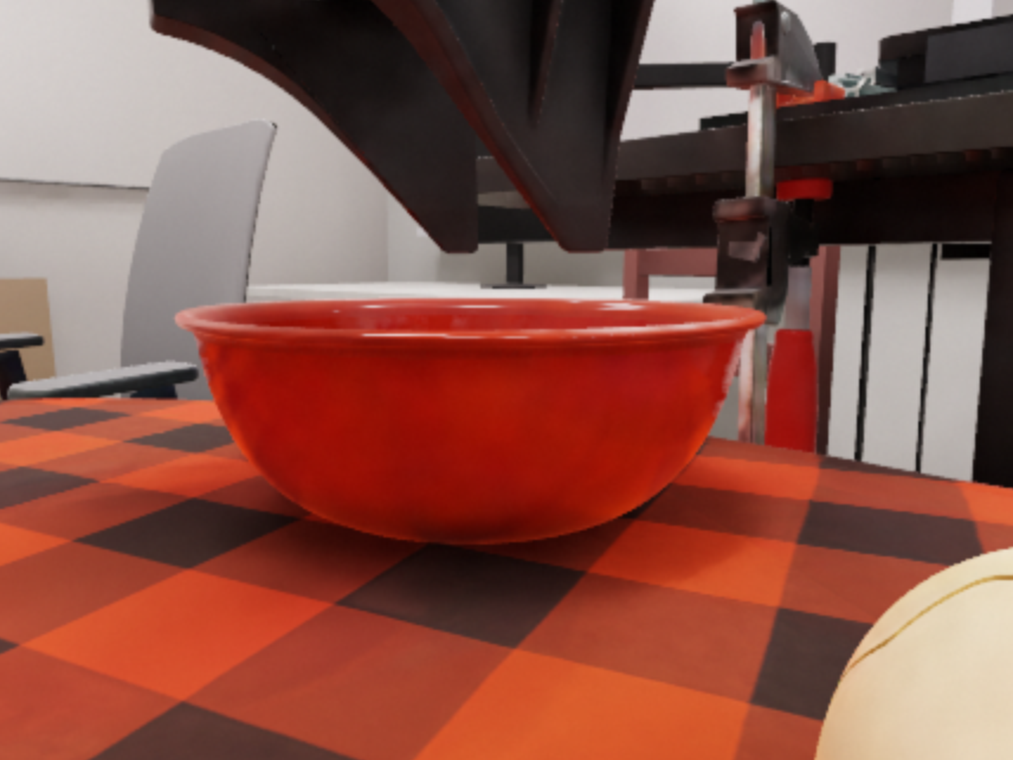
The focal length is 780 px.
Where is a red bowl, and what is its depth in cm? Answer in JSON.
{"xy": [514, 453], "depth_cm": 16.3}
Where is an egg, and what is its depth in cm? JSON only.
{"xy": [940, 588], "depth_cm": 6.8}
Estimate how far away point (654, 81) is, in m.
0.877
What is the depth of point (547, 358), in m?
0.156
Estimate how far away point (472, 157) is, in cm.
26.3
